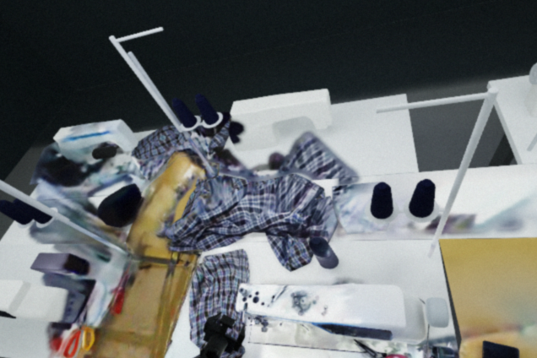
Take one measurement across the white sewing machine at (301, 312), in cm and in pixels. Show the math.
Real span ≈ 55.4 cm
Edge pixels: (235, 308), (424, 322)
Span in pixels = √((424 − 235)² + (322 − 308)²) = 190 px
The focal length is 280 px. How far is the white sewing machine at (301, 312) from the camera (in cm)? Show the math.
Distance from the camera = focal length × real span / span in pixels = 280 × 55.4 / 190 = 81.6 cm
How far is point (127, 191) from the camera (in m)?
1.586
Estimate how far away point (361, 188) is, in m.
1.251
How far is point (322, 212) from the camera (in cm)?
118.7
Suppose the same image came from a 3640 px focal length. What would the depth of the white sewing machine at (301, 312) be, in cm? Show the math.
Distance from the camera = focal length × real span / span in pixels = 3640 × 55.4 / 190 = 1061.3 cm
